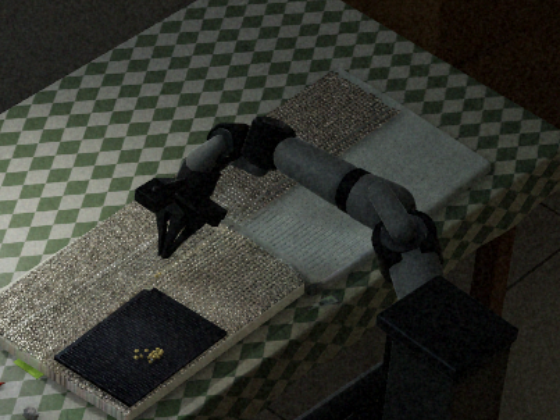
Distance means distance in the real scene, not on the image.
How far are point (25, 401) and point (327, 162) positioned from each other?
1.720 ft

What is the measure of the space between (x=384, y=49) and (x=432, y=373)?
132.3cm

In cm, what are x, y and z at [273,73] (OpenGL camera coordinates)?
(-1.1, 21.8, -407.2)

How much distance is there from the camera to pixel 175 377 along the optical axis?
350.7 cm

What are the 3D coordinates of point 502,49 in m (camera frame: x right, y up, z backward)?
(0.419, 0.303, -4.806)

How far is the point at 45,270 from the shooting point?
3.652 m

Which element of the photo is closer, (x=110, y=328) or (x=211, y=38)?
(x=110, y=328)

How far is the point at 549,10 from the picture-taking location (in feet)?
15.882

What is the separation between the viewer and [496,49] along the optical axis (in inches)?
188.71

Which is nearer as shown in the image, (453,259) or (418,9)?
(453,259)

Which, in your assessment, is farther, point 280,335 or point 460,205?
point 460,205

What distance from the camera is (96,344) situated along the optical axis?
3.539m

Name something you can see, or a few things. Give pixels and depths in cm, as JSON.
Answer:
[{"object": "black grooved tray", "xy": [192, 337], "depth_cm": 356.1}, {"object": "beaded rectangular slab", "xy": [127, 246], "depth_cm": 370.2}]

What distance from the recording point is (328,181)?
3.458 metres

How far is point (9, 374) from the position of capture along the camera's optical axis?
11.553ft

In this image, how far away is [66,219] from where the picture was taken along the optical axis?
3.774m

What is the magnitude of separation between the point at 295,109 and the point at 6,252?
1.771 ft

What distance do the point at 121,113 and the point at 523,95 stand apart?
1.227 m
